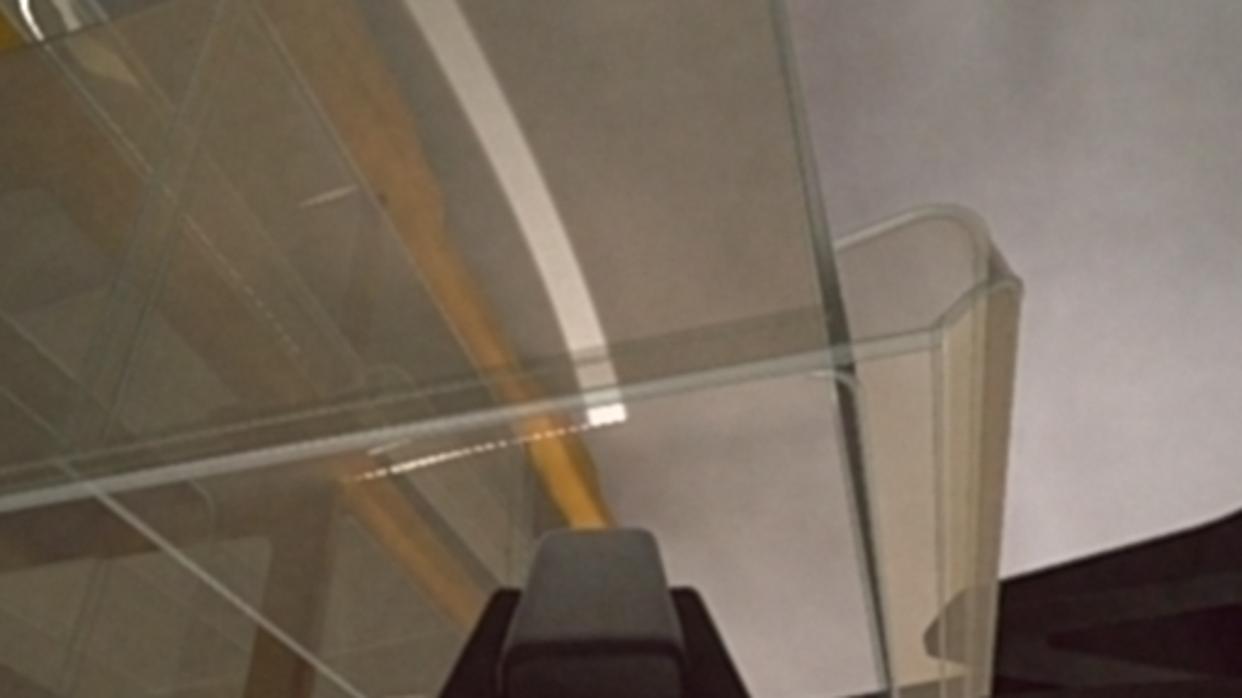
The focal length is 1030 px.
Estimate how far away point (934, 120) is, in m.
0.295
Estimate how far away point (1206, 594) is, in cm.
12.9
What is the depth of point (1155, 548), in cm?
12.9
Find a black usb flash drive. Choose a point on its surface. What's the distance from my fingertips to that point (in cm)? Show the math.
Where the fingertips would meet: pixel (596, 616), depth ~ 12.5 cm
Black usb flash drive: pixel (596, 640), depth ~ 9.8 cm
Ahead = object depth - fingertip depth = 9.8 - 12.5 = -2.7 cm
Right of the fingertips ~ 0.0 cm
Down from the fingertips ~ -0.2 cm
Straight-line distance = sqrt(ahead**2 + right**2 + down**2) = sqrt((-2.7)**2 + 0.0**2 + (-0.2)**2) = 2.7 cm
